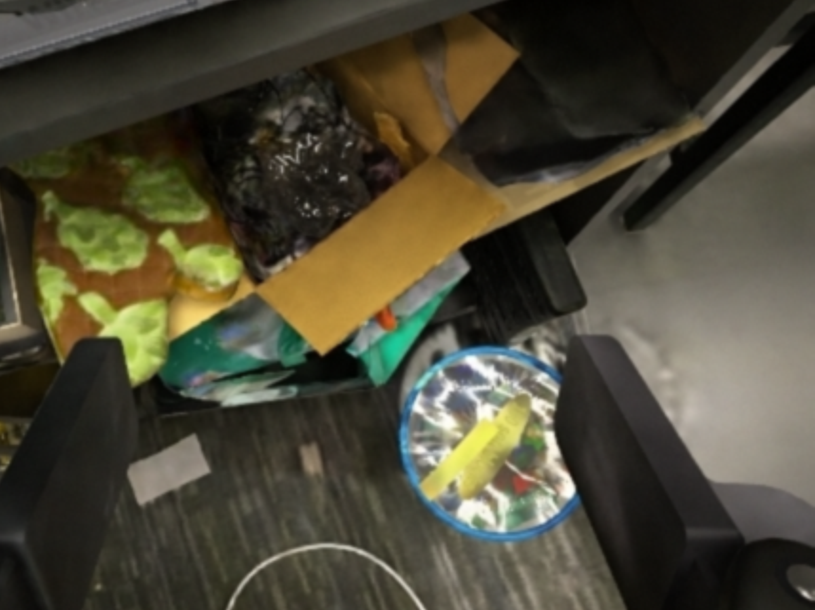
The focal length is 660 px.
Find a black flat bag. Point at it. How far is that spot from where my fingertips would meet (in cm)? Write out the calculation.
Where the fingertips would meet: pixel (344, 356), depth: about 11.2 cm
Black flat bag: pixel (586, 35), depth: about 58.8 cm
Forward = object depth - fingertip depth = 58.8 - 11.2 = 47.6 cm
Right of the fingertips: about 22.8 cm
Down from the fingertips: about -24.0 cm
Total distance = sqrt(forward^2 + right^2 + down^2) = sqrt(47.6^2 + 22.8^2 + (-24.0)^2) = 58.0 cm
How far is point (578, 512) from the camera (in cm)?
127.9
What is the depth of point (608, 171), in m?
0.595
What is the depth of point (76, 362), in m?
0.093
